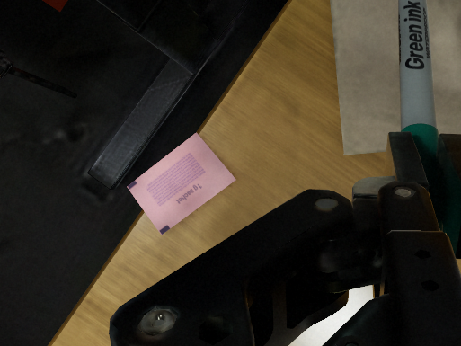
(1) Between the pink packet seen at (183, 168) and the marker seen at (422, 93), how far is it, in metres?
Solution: Approx. 0.174 metres.
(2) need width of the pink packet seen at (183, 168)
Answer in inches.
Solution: Approx. 1.4 inches.
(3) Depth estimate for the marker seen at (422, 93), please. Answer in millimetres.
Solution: Approx. 178 millimetres.
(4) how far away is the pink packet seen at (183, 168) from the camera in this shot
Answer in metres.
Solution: Approx. 0.310 metres.
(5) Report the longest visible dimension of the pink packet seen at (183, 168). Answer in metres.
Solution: Approx. 0.053 metres.
